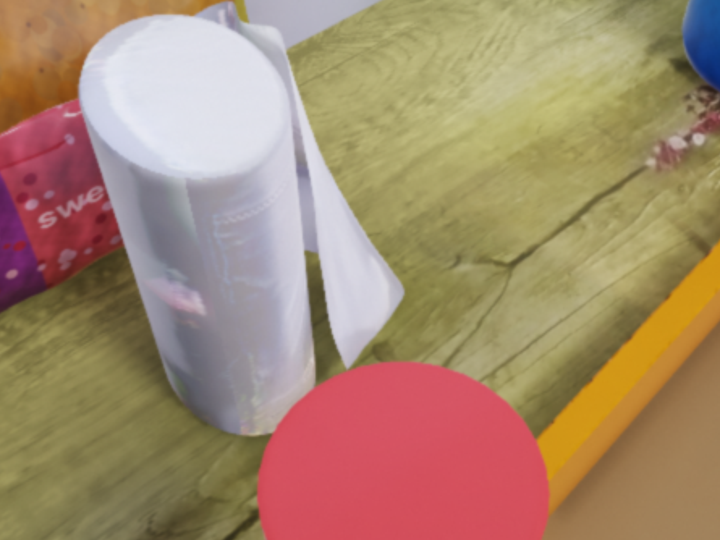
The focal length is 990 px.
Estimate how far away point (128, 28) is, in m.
0.327
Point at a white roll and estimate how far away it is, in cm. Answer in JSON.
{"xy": [232, 167], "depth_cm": 28.9}
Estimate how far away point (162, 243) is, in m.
0.316
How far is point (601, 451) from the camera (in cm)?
39.5
